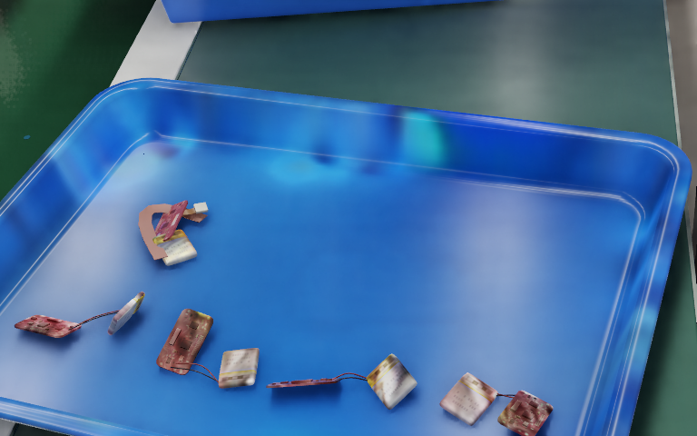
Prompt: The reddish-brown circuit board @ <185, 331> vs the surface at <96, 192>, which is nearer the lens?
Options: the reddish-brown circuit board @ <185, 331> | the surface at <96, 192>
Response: the reddish-brown circuit board @ <185, 331>

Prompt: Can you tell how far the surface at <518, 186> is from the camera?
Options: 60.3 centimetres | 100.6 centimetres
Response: 60.3 centimetres

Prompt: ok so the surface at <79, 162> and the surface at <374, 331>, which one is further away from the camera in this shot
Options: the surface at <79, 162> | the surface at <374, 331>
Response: the surface at <79, 162>

